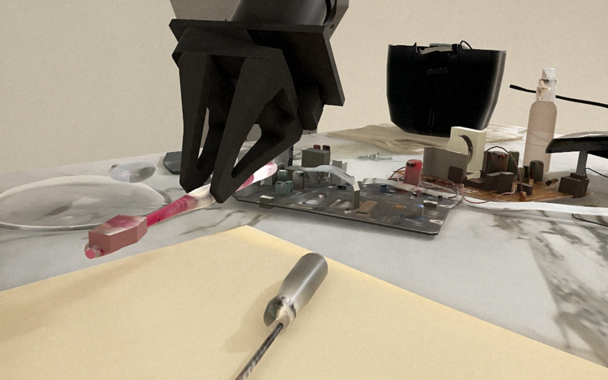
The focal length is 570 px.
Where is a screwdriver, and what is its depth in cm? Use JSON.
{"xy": [300, 285], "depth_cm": 29.8}
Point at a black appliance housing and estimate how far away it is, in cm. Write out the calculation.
Pixel: (439, 104)
Endpoints: (386, 83), (498, 96)
Size in pixels = sqrt((498 - 386)^2 + (96 - 83)^2) = 113 px
Real size: about 17.8 cm
Depth = focal length * real size / size in pixels = 570 * 17.8 / 113 = 89.8 cm
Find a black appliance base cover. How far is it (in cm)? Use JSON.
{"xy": [598, 143], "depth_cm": 61.2}
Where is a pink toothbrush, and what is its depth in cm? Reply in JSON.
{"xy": [109, 238], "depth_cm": 24.3}
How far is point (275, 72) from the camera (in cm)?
31.7
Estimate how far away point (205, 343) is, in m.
0.27
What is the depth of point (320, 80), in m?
0.36
